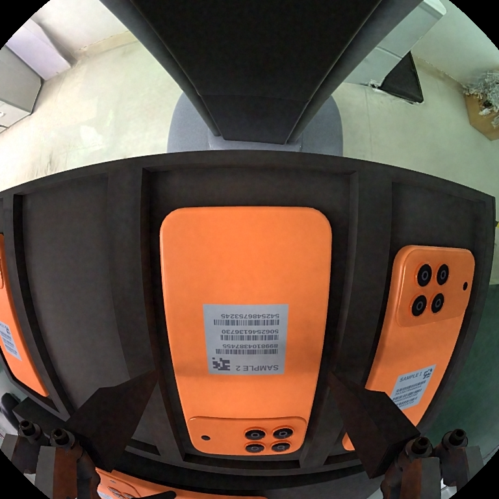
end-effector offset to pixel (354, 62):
right 10.0 cm; up 23.8 cm; forward 3.4 cm
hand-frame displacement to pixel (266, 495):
right 1.9 cm; down 16.0 cm; forward 0.7 cm
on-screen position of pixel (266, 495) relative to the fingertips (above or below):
below
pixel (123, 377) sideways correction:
left 7.9 cm
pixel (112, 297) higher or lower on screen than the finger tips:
higher
